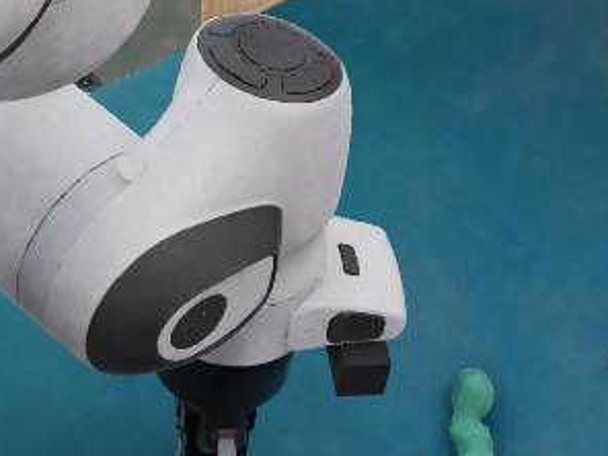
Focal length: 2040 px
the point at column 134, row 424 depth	1.24 metres
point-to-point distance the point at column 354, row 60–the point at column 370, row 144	0.09 metres
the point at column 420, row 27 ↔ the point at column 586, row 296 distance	0.27 metres
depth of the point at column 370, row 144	1.40 metres
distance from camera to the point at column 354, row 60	1.46 metres
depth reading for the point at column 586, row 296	1.32 metres
